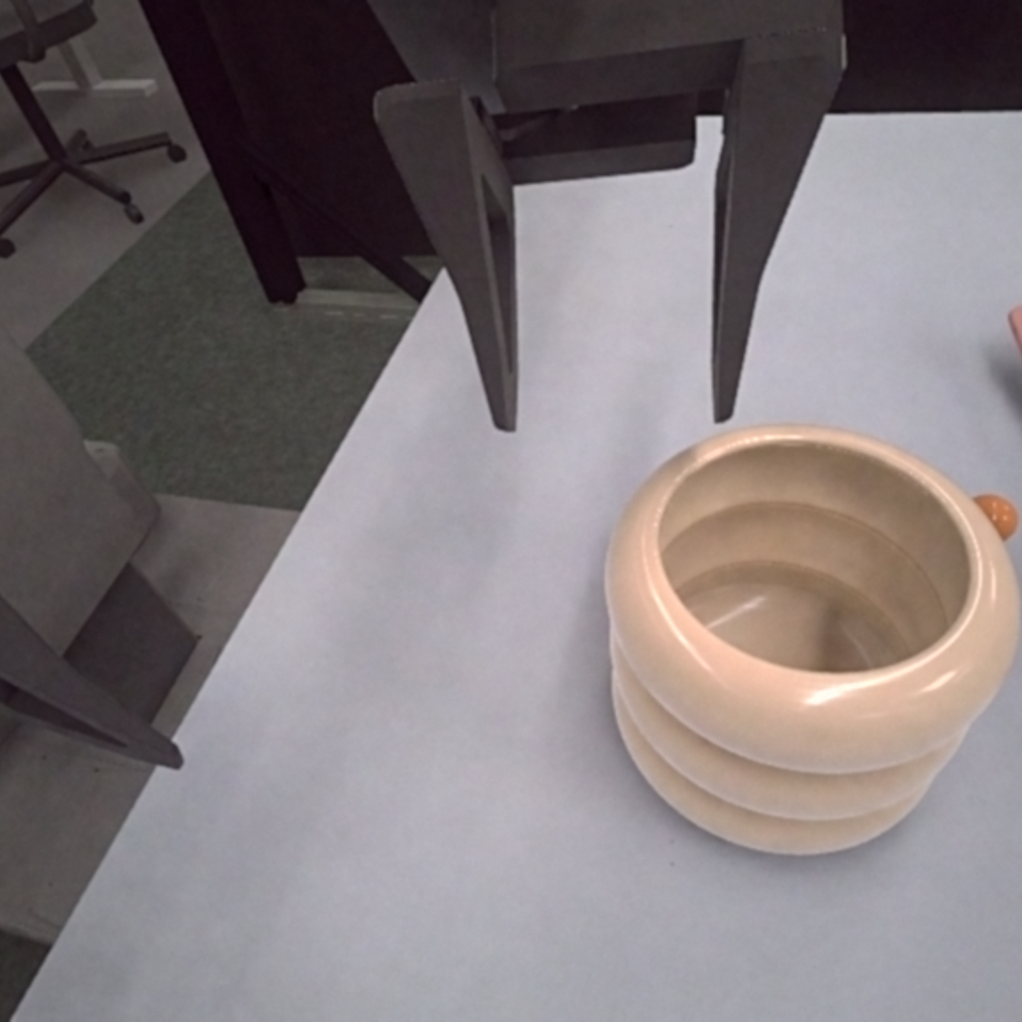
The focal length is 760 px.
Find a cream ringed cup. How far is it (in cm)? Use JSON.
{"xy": [751, 575], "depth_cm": 28.9}
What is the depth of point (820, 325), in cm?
39.9
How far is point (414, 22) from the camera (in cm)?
17.9
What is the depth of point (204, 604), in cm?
88.8
